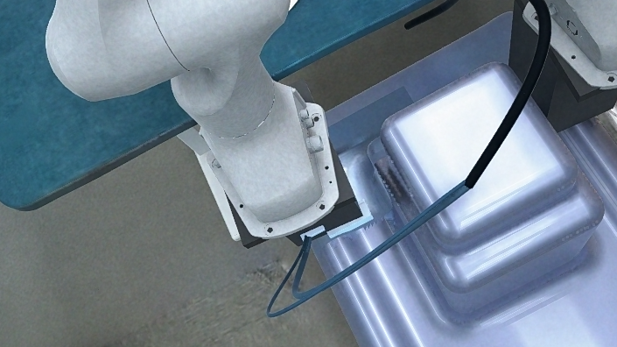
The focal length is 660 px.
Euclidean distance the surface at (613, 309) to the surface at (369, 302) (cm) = 42
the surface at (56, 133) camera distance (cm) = 109
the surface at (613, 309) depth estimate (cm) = 114
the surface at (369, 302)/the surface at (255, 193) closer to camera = surface at (255, 193)
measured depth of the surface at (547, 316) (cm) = 116
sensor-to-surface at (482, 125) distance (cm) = 89
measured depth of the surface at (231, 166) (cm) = 88
